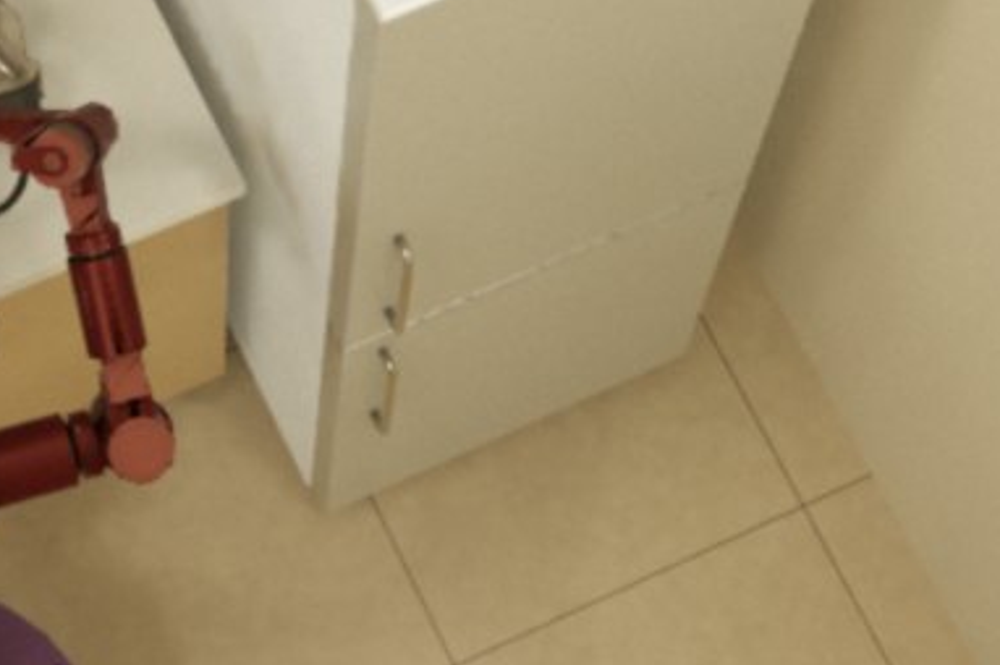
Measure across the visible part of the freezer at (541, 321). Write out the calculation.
True size ≈ 63.7 cm
Edge pixels: (316, 422), (725, 240)
Size in pixels = √((725 - 316)² + (422 - 240)²) = 448 px
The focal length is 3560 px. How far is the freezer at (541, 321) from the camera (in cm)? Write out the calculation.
Distance from the camera = focal length · true size / size in pixels = 3560 · 63.7 / 448 = 506.2 cm
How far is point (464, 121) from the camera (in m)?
4.198
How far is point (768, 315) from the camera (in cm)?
561.0
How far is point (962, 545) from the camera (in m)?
5.254
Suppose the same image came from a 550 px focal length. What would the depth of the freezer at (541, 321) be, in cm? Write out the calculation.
Distance from the camera = focal length · true size / size in pixels = 550 · 63.7 / 448 = 78.2 cm
